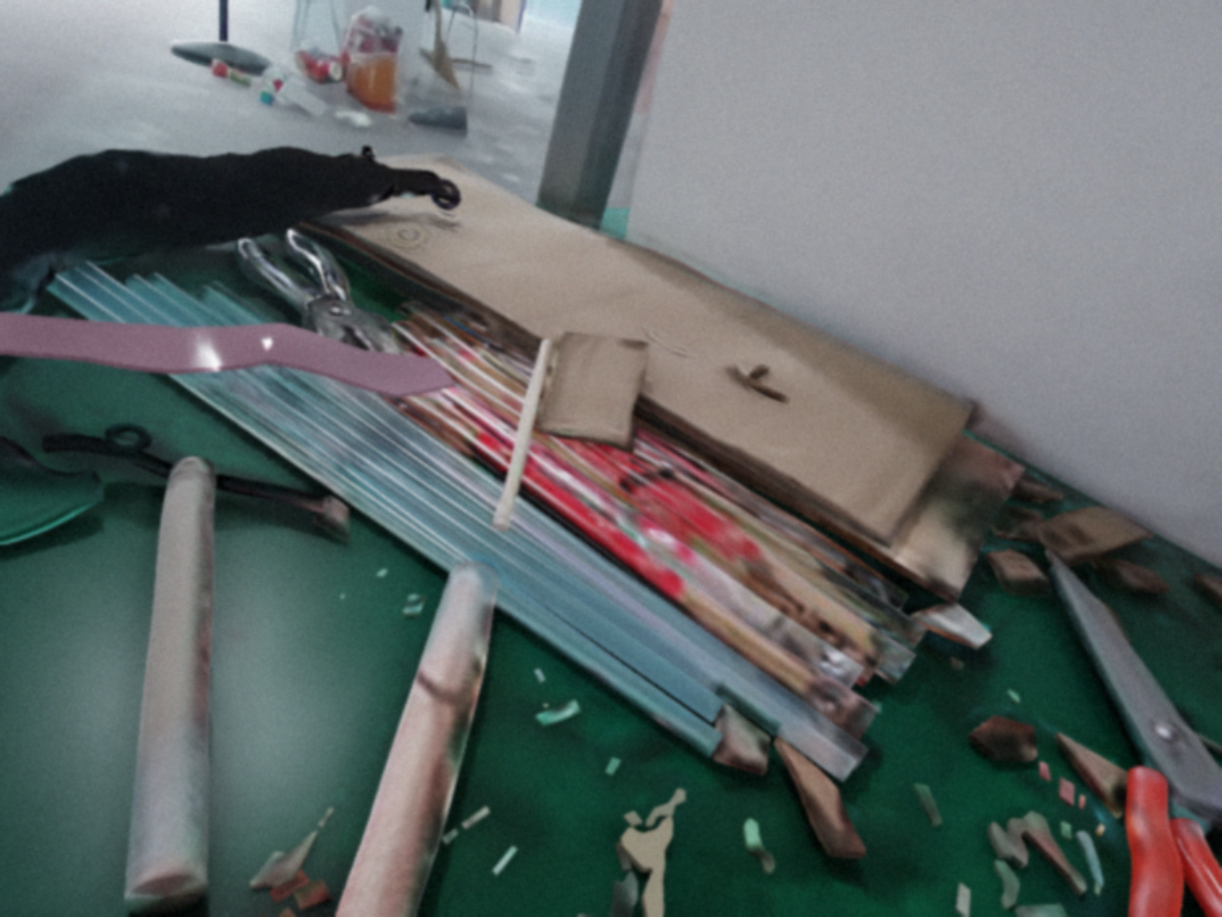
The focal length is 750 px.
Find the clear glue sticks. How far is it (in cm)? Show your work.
Position in the image: (613, 575)
Endpoints: (515, 497), (862, 760)
Span in pixels = sqrt((862 - 515)^2 + (760 - 497)^2) = 435 px
True span: about 13.1 cm
Depth = focal length * true span / span in pixels = 750 * 13.1 / 435 = 22.6 cm
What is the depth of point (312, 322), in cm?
31.0
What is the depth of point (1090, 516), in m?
0.369
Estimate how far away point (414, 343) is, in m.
0.322
